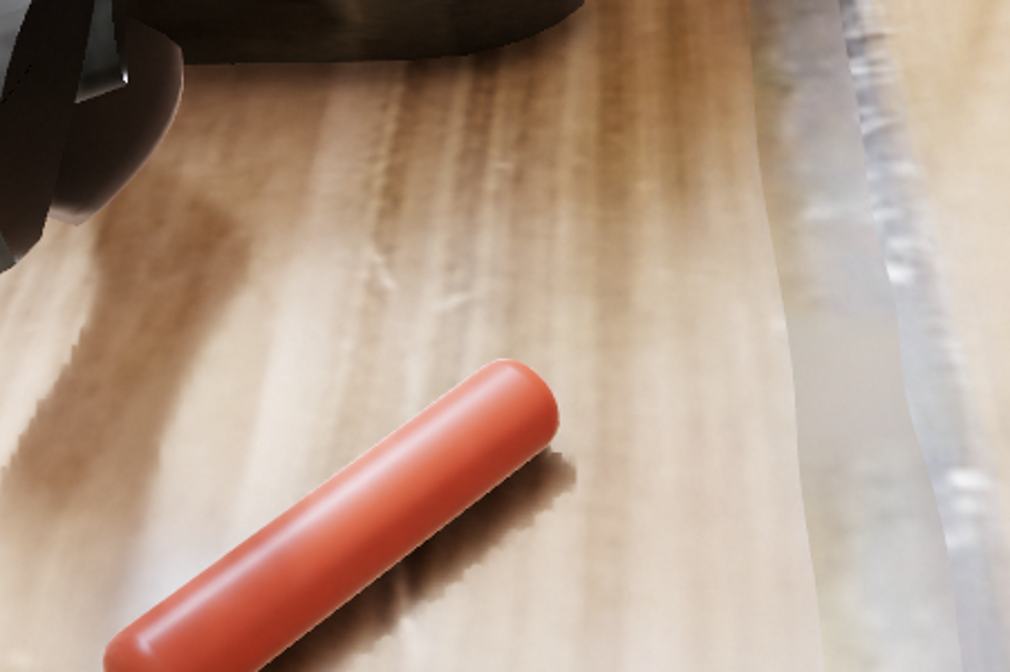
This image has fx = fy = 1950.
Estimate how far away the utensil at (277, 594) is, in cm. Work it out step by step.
Actual size ~ 1.4 cm
Endpoints: (239, 542), (306, 633)
Apparent size = sqrt((306 - 239)**2 + (633 - 542)**2) = 113 px
Depth = focal length * actual size / apparent size = 1950 * 1.4 / 113 = 24.2 cm
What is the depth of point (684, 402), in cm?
27.5
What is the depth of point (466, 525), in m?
0.26
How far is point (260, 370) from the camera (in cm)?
29.0
